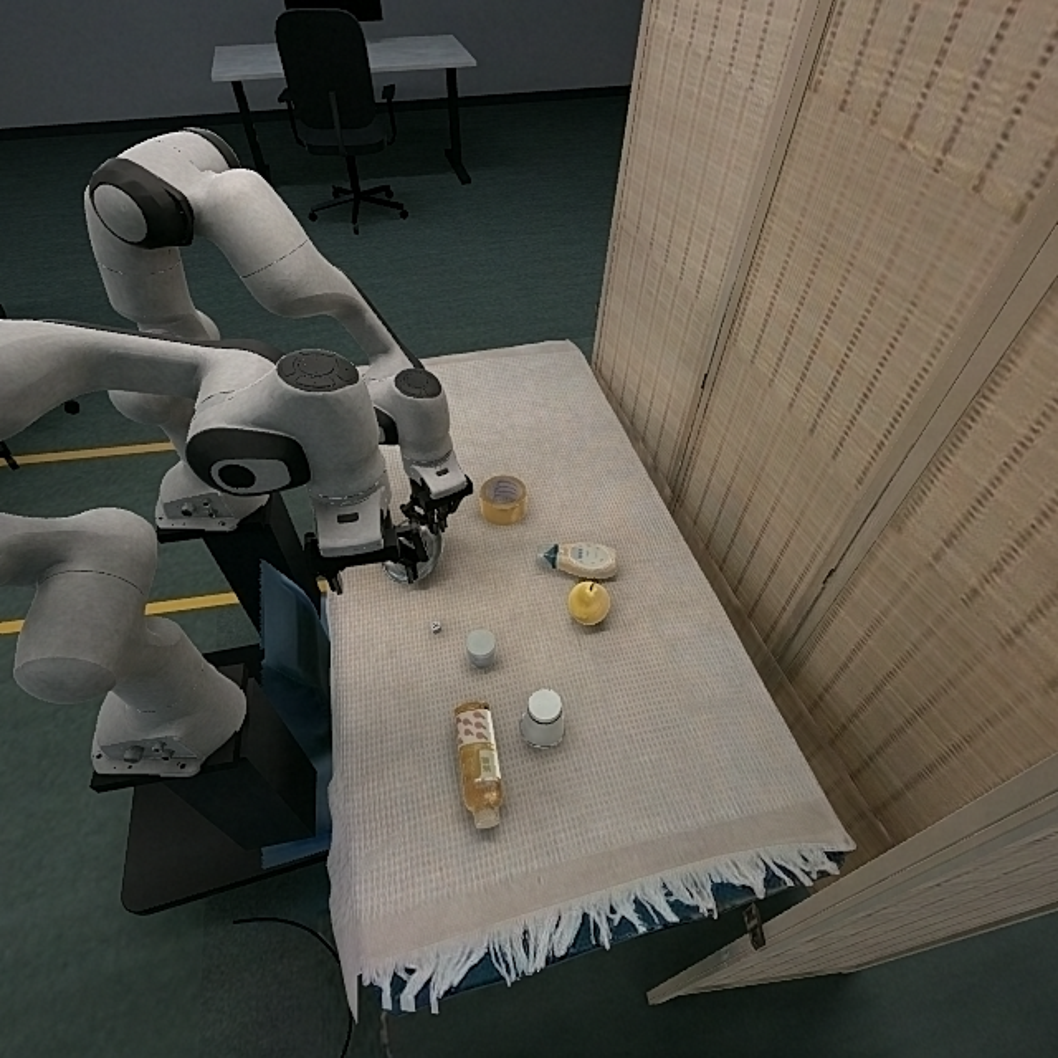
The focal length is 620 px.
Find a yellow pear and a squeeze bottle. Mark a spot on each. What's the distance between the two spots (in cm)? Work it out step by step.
Yellow pear: at (590, 605), depth ≈ 109.4 cm
Squeeze bottle: at (589, 552), depth ≈ 120.3 cm
Difference across the image ≈ 8.9 cm
Depth difference = 120.3 - 109.4 = 10.9 cm
Total distance = √(difference across the image² + depth difference²) = √(8.9² + 10.9²) = 14.1 cm
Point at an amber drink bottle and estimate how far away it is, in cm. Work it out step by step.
Location: (478, 746)
Opposite edges: (469, 702), (485, 806)
Span in the image = √((485 - 469)² + (806 - 702)²) = 105 px
Actual span ≈ 15.5 cm
Distance = focal length × actual span / span in the image = 620 × 15.5 / 105 = 91.5 cm
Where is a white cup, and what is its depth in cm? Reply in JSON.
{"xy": [543, 713], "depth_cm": 94.3}
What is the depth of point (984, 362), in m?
0.723
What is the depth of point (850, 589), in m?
1.040
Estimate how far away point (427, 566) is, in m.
1.195
